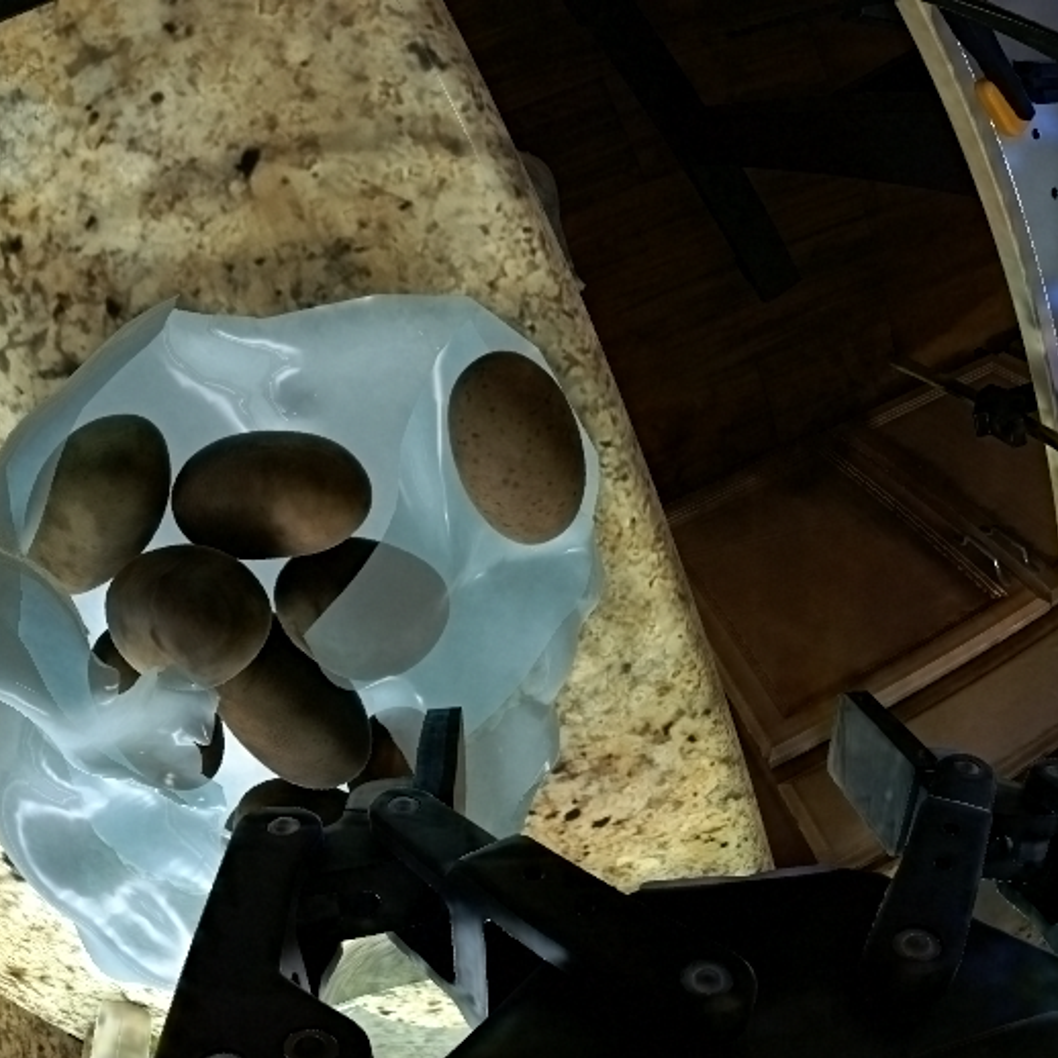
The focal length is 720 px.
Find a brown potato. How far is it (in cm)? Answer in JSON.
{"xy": [182, 621], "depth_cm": 20.8}
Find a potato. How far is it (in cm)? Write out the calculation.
Position in the image: (542, 454)
Edges: (485, 353), (548, 541)
Size in the image = sqrt((548 - 485)**2 + (541 - 353)**2) = 198 px
True size ~ 7.0 cm
Depth = focal length * true size / size in the image = 720 * 7.0 / 198 = 25.5 cm
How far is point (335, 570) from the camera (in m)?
0.25
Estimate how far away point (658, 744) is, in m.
0.38
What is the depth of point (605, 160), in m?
1.00
